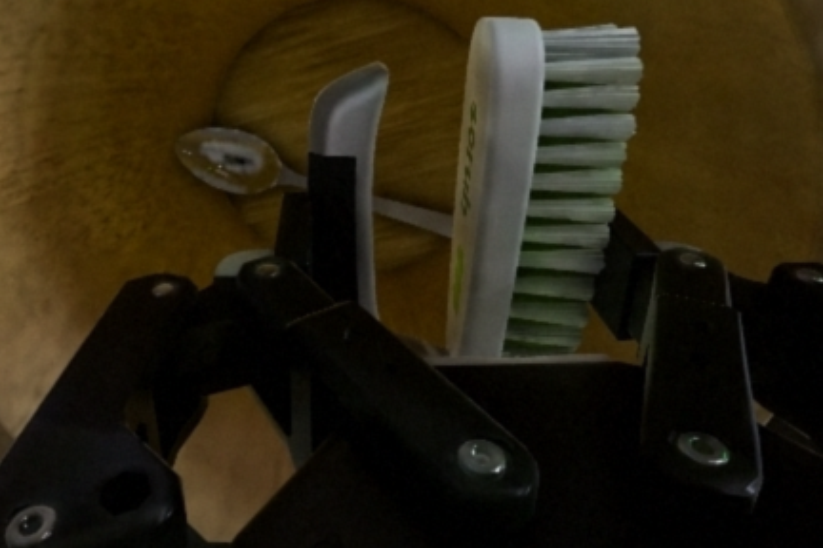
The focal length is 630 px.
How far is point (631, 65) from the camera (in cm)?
12.6
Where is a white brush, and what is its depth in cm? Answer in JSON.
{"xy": [524, 88], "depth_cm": 13.0}
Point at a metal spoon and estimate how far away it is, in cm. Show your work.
Pixel: (214, 153)
Edges: (234, 191), (249, 133)
Apparent size = √((249 - 234)² + (191 - 133)²) = 60 px
Real size ≈ 3.1 cm
Distance = focal length × real size / apparent size = 630 × 3.1 / 60 = 32.5 cm
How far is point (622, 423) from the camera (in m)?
0.09
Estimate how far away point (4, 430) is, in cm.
22.7
